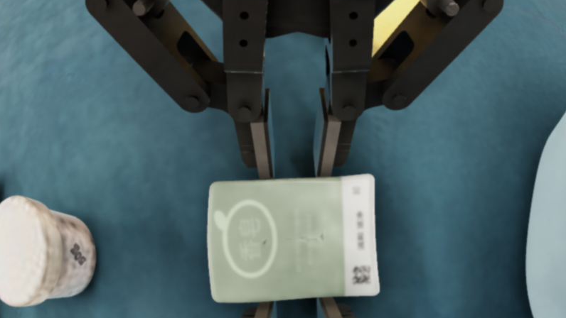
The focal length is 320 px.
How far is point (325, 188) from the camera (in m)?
0.13
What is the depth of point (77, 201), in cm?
16.2
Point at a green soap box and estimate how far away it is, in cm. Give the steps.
Pixel: (305, 237)
Edges: (207, 243), (375, 234)
Span in the image = √((375 - 207)² + (243 - 234)²) = 168 px
Physical span ≈ 7.1 cm
Depth = focal length × physical span / span in the image = 320 × 7.1 / 168 = 13.5 cm
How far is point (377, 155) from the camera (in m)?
0.17
